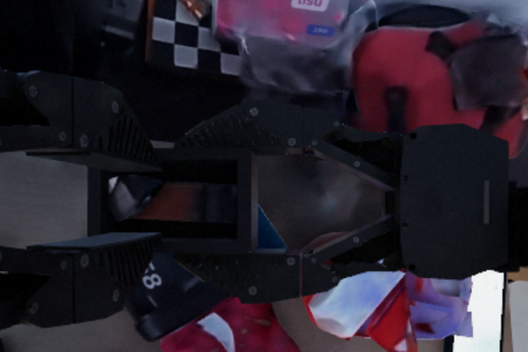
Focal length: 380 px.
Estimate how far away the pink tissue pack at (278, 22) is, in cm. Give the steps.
Actual size ~ 25.1 cm
Opposite edges: (212, 11), (369, 38)
Size in pixels = sqrt((369 - 212)**2 + (38 - 11)**2) = 159 px
Depth = focal length * actual size / size in pixels = 380 * 25.1 / 159 = 60.0 cm
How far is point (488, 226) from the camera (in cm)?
19.3
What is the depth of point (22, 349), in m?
0.344
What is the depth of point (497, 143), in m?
0.192
